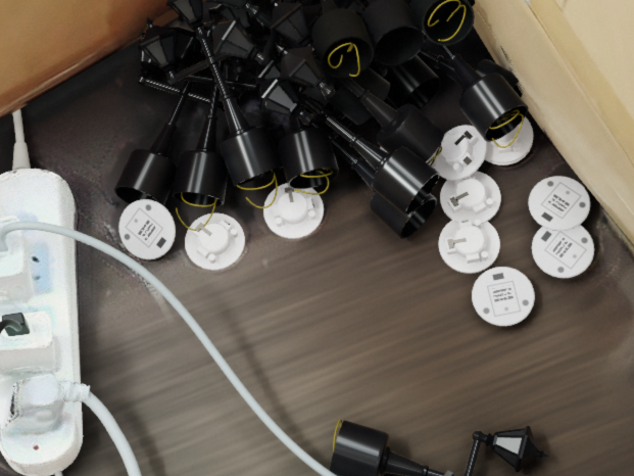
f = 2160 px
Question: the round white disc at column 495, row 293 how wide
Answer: 0.04 meters.

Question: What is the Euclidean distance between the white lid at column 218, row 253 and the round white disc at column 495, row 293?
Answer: 0.18 meters.

